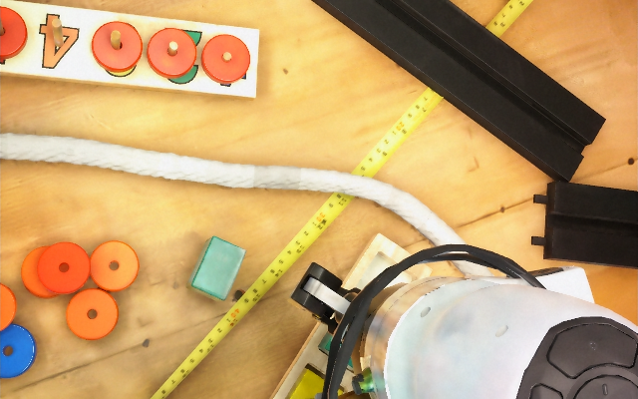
distance point (150, 89) to the tape measure located at (334, 210) (inches):
7
the red ring located at (130, 42) distance to camera (inches):
27
sensor-to-teal block located at (227, 256) distance (inches):
26
range the red ring located at (130, 42) to the orange ring located at (102, 327) (inches):
8
the long black rail located at (537, 111) vs the white rope located at (66, 154) farther:
long black rail
